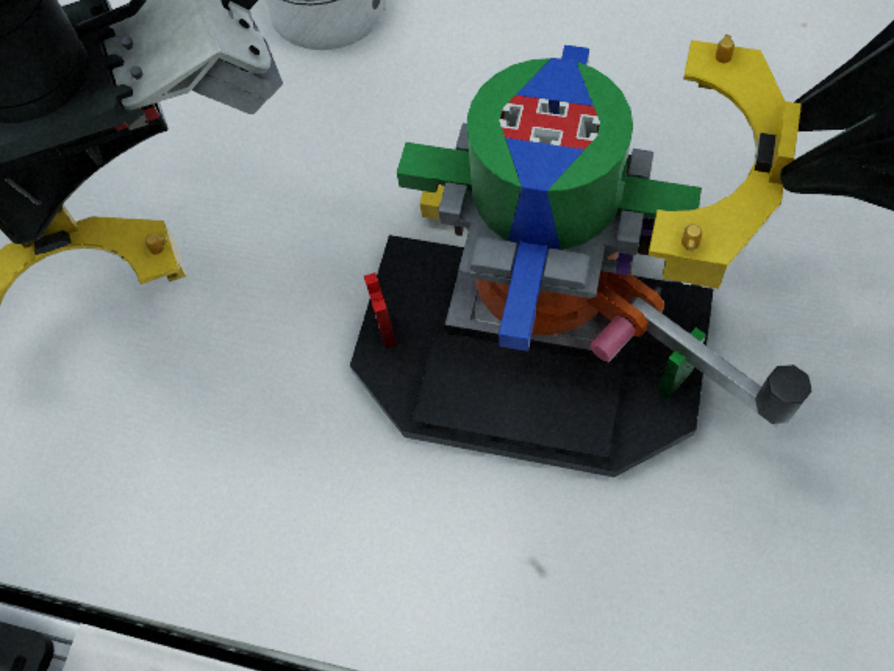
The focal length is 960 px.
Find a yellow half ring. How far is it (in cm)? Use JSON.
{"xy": [736, 71], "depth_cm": 45.8}
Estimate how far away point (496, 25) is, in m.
0.684
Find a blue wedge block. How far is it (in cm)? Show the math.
Location: (546, 171)
Endpoints: (514, 348), (544, 144)
Span in the image = √((544 - 514)² + (348 - 144)²) = 206 px
True span ≈ 9.4 cm
Distance from the camera = focal length · true span / span in the image = 960 · 9.4 / 206 = 43.8 cm
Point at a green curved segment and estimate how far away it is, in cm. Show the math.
Location: (600, 193)
Endpoints: (583, 64), (628, 210)
Span in the image = √((628 - 583)² + (210 - 64)²) = 153 px
True span ≈ 7.4 cm
Distance from the camera = focal length · true span / span in the image = 960 · 7.4 / 153 = 46.4 cm
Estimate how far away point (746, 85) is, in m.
0.454
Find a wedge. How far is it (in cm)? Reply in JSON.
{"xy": [547, 129], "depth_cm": 44.0}
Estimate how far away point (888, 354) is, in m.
0.563
